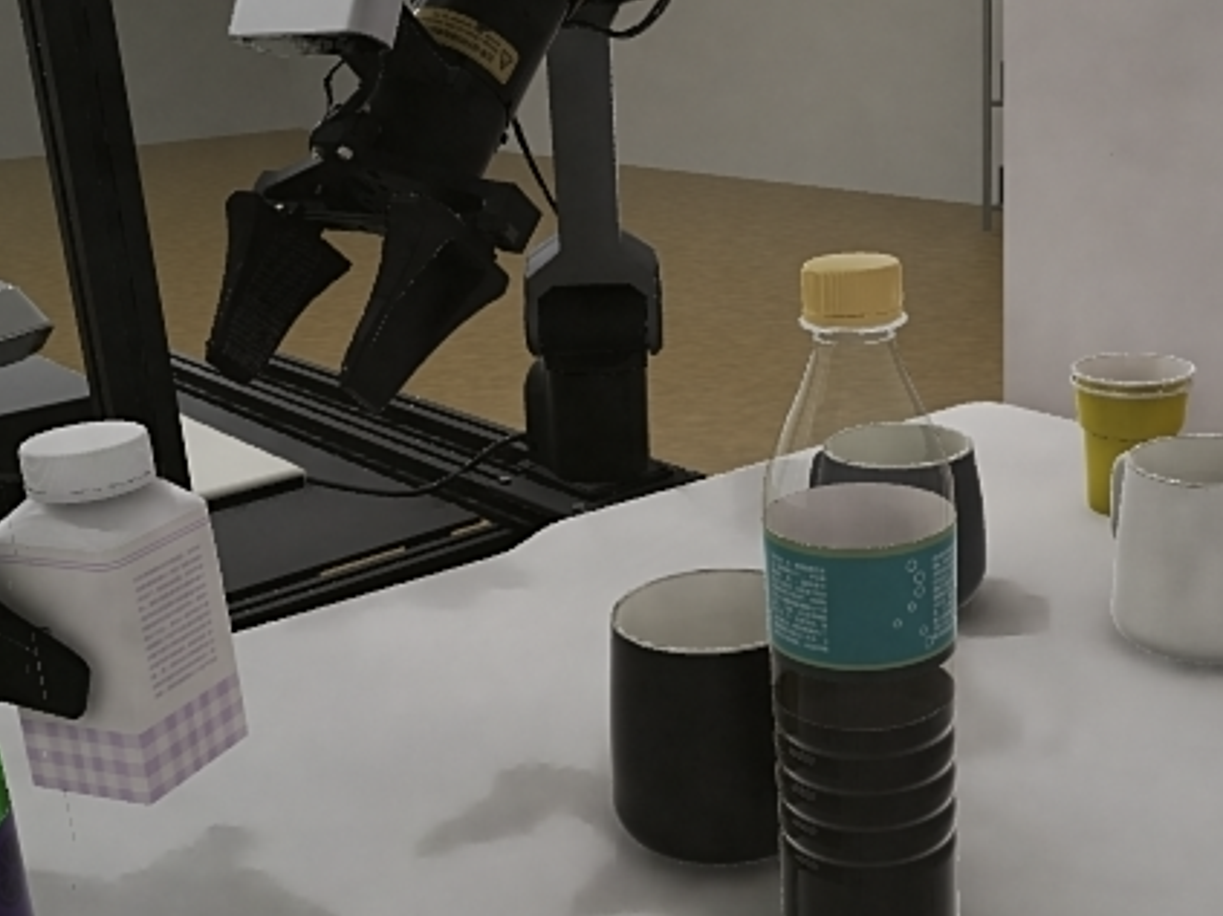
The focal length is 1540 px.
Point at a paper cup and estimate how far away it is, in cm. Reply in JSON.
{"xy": [1143, 365], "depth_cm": 95.5}
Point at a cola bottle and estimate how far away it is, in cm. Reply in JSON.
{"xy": [839, 489], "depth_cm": 45.9}
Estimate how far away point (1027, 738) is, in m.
0.676
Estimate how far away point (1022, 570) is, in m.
0.861
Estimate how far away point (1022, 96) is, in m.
1.110
